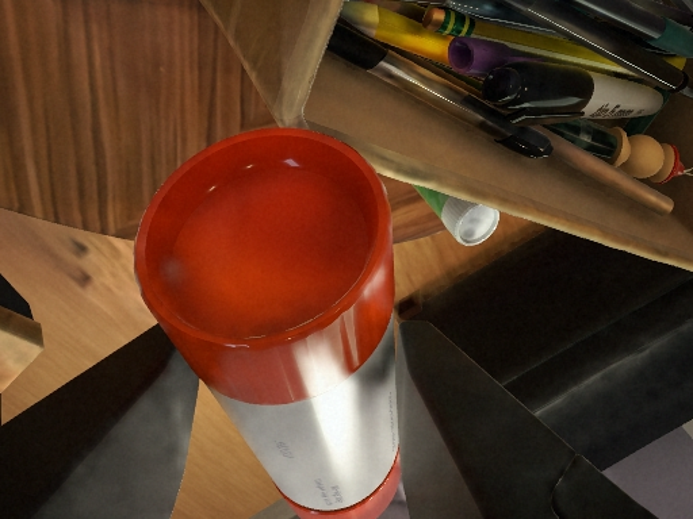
Of the surface at [448, 310] and the dark writing utensil @ [547, 16], the one in front from the camera's view is the dark writing utensil @ [547, 16].
Of the surface at [106, 122] and the glue stick @ [271, 323], the one in front from the camera's view is the glue stick @ [271, 323].
Of the surface at [500, 427] and the pen @ [435, 92], the one in front from the camera's view is the surface at [500, 427].
Of the surface at [600, 273] and the surface at [383, 484], the one in front from the camera's view is the surface at [383, 484].
Of the surface at [167, 299] and the surface at [533, 285], the one in front from the camera's view is the surface at [167, 299].
The distance from the glue stick @ [271, 323] to the surface at [383, 484] is 7.5 cm.
